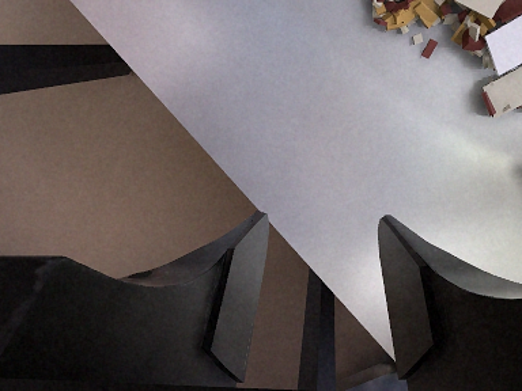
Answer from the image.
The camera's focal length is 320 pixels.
Depth reading at the surface at 355,83? I need it in centimetres.
21.4 centimeters.

Current distance from fingertips to the white plate at 503,50? I need it in centimetres.
14.6 centimeters.

Is the surface at 193,63 right of the gripper or left of it?
Left.

Figure out the distance from the fingertips to the surface at 355,240. I need it in centimetres.
13.1 centimeters.

To get my fingers lined up with the surface at 355,83, which way and how far do I move sideways? I need it in centimetres.
2.1 centimeters to the right.

Measured only along the gripper's pointing direction, how far away from the fingertips is the surface at 193,63? I need it in centimetres.
11.6 centimeters.

